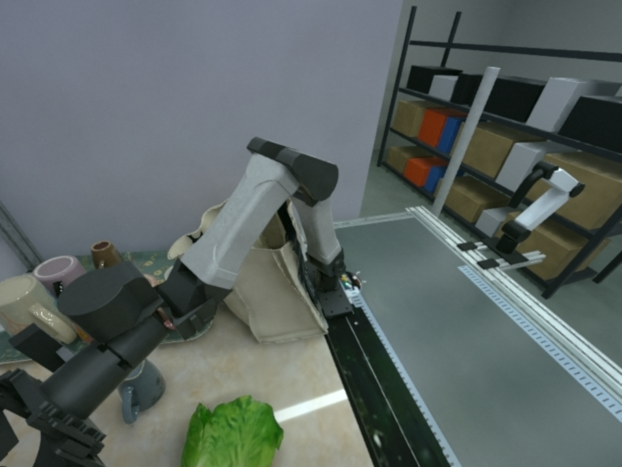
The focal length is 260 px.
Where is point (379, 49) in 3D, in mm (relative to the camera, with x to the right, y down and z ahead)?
(186, -497, 714)

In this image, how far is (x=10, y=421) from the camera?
0.449 metres

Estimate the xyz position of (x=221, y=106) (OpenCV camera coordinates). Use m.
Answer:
(-0.230, -0.326, 0.678)

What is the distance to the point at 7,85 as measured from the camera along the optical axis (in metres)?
0.538

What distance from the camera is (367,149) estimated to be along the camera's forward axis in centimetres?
88.4

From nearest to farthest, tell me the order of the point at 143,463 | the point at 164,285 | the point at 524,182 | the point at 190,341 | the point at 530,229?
the point at 164,285 < the point at 143,463 < the point at 190,341 < the point at 524,182 < the point at 530,229

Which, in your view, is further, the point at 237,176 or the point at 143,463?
the point at 237,176

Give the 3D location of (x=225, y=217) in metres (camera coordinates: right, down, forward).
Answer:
(-0.113, -0.021, 0.348)

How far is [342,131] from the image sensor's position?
2.689 feet

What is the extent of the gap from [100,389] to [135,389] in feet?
0.702

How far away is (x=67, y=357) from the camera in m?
0.301

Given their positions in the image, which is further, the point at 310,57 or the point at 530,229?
the point at 530,229

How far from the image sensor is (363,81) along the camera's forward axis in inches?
29.53

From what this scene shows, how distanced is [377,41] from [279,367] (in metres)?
0.839

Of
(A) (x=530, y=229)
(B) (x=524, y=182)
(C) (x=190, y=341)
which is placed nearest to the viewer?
(C) (x=190, y=341)

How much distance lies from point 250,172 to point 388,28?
0.630 metres

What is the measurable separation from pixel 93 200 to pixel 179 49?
45.5cm

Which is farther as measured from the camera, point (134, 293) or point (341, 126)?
point (341, 126)

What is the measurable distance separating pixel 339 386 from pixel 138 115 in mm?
764

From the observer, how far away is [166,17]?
0.551 m

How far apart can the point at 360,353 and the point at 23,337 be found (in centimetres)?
53.9

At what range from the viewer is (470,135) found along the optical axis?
3.671 feet

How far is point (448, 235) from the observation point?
3.174 feet
